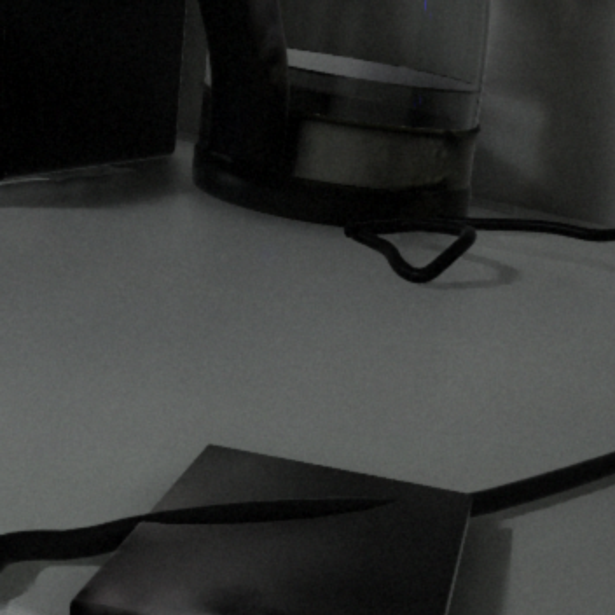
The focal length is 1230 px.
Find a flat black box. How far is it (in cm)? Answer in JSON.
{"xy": [318, 607], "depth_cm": 24.4}
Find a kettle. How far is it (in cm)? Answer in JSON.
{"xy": [250, 189], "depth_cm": 65.1}
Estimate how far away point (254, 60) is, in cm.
60.0
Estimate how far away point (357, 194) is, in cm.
64.5
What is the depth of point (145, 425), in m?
0.349
